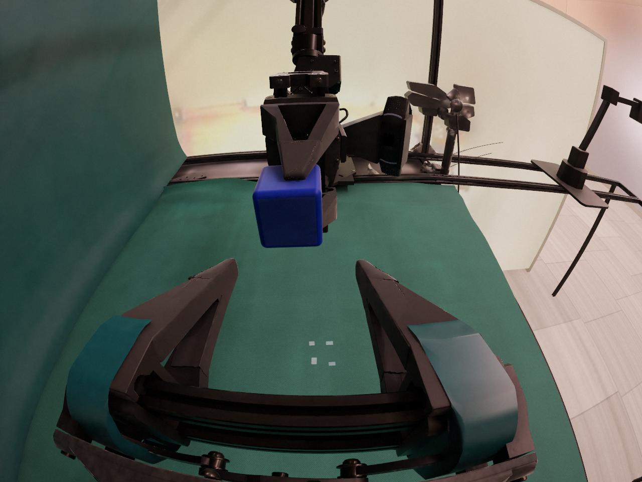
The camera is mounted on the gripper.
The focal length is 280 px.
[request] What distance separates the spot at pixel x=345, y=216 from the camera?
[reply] about 53 cm
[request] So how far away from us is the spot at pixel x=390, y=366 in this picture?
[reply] about 11 cm
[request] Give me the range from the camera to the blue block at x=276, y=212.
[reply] about 16 cm
